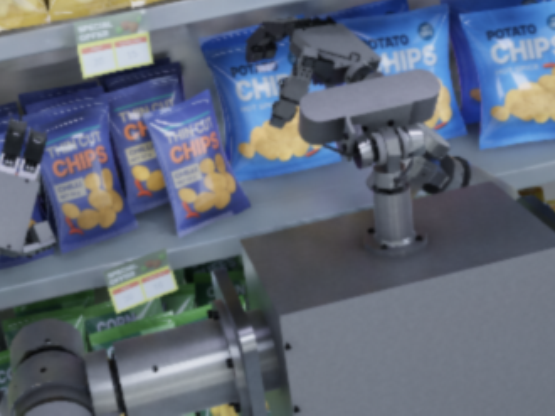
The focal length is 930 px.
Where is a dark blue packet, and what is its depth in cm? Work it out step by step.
Location: (68, 155)
Edges: (64, 116), (100, 241)
Apparent span = √((100 - 64)² + (241 - 116)²) = 130 px
Physical span ≈ 20.6 cm
Distance = focal length · physical span / apparent span = 930 · 20.6 / 130 = 147.4 cm
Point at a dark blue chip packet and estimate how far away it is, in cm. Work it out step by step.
Location: (187, 170)
Edges: (173, 106), (215, 222)
Apparent span = √((215 - 173)² + (222 - 106)²) = 123 px
Physical span ≈ 19.7 cm
Distance = focal length · physical span / apparent span = 930 · 19.7 / 123 = 149.0 cm
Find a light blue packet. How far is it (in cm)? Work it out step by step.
Location: (512, 86)
Edges: (520, 6), (540, 139)
Apparent span = √((540 - 520)² + (139 - 6)²) = 134 px
Physical span ≈ 23.0 cm
Distance = focal length · physical span / apparent span = 930 · 23.0 / 134 = 159.6 cm
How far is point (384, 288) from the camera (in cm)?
93.6
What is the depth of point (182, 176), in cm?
144.6
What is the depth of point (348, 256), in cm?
100.3
